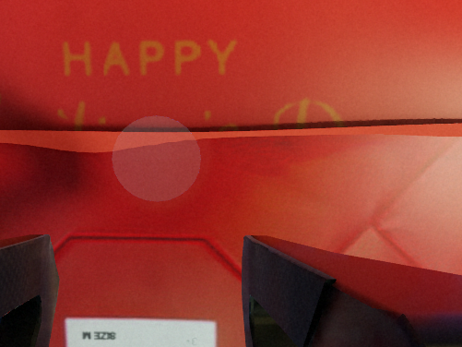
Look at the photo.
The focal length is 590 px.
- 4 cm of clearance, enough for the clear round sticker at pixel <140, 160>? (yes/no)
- Yes.
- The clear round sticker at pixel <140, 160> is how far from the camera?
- 15.9 cm.
